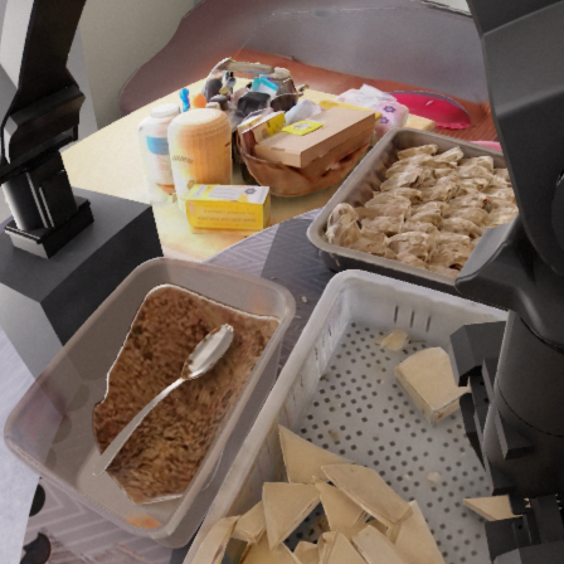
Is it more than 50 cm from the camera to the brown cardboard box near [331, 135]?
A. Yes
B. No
A
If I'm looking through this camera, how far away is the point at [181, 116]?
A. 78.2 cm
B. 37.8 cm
A
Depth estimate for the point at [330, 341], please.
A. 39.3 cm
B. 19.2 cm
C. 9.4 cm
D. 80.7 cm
A
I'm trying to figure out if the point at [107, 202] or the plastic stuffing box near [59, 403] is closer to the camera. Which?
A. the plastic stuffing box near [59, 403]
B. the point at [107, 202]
A
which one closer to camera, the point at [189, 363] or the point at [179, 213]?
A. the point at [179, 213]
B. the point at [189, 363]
B
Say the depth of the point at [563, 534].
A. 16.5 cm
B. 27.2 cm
A
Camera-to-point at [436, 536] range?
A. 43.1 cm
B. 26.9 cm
B
